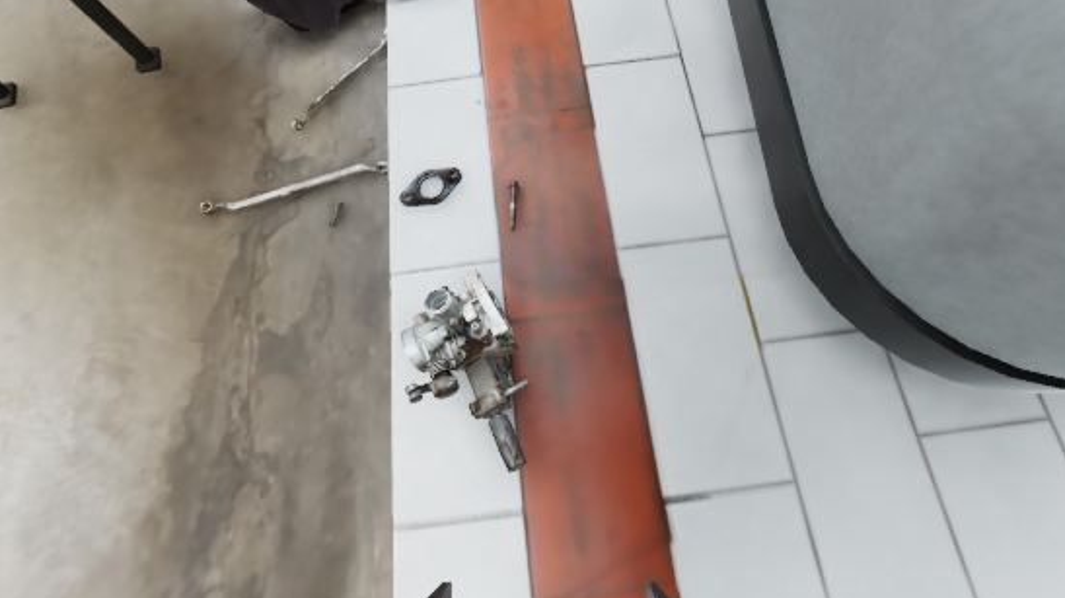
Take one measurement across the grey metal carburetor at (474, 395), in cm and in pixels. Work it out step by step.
True span ≈ 13.6 cm
Edge pixels: (427, 296), (511, 473)
Span in the image = √((511 − 427)² + (473 − 296)²) = 196 px
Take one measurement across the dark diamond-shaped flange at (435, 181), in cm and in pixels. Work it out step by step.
True span ≈ 5.3 cm
Edge pixels: (411, 206), (450, 167)
Span in the image = √((450 − 411)² + (206 − 167)²) = 55 px
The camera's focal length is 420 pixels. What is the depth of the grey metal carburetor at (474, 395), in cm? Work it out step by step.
Depth = focal length × true span / span in the image = 420 × 13.6 / 196 = 29.1 cm
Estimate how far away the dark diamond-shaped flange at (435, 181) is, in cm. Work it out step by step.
Depth = focal length × true span / span in the image = 420 × 5.3 / 55 = 40.5 cm
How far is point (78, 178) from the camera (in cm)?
46.8
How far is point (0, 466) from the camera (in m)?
0.38
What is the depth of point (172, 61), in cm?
51.4
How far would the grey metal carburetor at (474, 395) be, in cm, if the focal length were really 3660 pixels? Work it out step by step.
Depth = focal length × true span / span in the image = 3660 × 13.6 / 196 = 254.0 cm
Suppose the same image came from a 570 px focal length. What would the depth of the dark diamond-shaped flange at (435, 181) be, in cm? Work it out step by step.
Depth = focal length × true span / span in the image = 570 × 5.3 / 55 = 54.9 cm
